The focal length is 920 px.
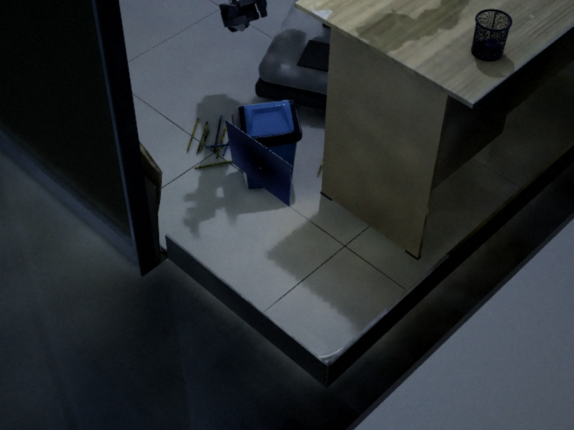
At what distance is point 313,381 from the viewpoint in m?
2.572

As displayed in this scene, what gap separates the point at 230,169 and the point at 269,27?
2.679ft

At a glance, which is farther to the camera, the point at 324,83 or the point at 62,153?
the point at 324,83

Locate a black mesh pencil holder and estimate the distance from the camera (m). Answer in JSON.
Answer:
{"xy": [484, 53], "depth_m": 2.405}

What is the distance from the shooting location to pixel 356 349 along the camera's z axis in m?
2.570

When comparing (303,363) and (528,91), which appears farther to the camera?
(528,91)

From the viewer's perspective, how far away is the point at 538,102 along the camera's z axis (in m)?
3.388

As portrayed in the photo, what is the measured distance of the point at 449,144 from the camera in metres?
2.568

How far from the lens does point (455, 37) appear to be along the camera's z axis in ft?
8.045

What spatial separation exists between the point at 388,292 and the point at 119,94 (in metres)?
1.026

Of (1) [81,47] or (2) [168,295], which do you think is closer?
(1) [81,47]

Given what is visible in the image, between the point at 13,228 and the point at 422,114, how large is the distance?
4.456ft

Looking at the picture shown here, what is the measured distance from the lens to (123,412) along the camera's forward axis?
98.33 inches

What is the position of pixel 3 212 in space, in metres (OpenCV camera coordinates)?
(-0.925, -0.009, 2.987)

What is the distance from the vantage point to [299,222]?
9.755 feet

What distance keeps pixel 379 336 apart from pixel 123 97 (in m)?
1.000

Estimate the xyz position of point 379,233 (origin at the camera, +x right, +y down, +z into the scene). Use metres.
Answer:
(0.295, 0.058, 2.948)

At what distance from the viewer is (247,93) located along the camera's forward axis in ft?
11.166
